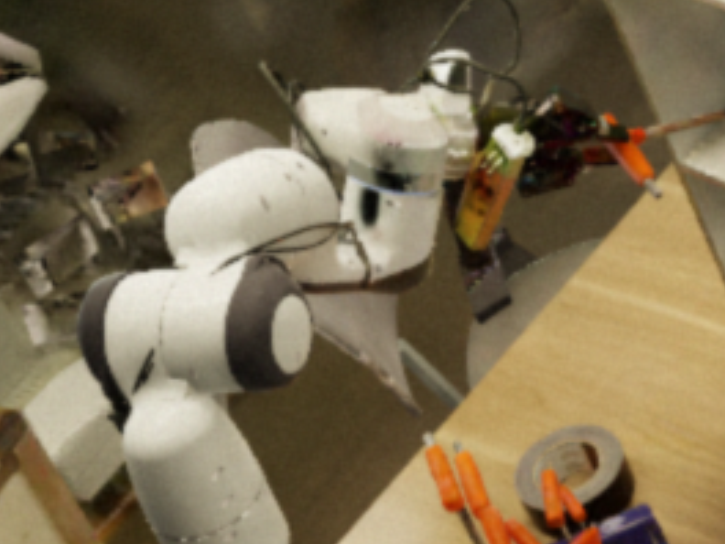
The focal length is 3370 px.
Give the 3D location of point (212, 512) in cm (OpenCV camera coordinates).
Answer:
(-13.1, 21.0, 294.1)

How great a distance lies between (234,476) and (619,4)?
2.655 feet

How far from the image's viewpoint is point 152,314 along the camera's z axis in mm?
2937

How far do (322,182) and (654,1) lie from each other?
1.983 feet

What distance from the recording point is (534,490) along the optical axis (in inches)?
147.25

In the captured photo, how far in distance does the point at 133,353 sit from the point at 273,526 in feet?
0.66

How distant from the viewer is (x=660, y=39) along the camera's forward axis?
354.9cm

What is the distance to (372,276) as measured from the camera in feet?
10.63

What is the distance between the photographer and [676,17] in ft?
11.66

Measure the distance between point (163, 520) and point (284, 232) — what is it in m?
0.28

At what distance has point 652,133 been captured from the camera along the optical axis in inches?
137.13

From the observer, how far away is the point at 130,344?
9.676 ft

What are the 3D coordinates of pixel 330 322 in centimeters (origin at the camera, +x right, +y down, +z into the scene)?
(-3.7, 5.9, 393.3)

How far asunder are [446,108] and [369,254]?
189 millimetres

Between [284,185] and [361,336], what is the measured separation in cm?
100.1

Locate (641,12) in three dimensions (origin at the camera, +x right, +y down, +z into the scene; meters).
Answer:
(0.291, -0.271, 3.518)

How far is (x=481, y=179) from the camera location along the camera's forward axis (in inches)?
131.30

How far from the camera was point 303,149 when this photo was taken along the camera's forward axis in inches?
130.29
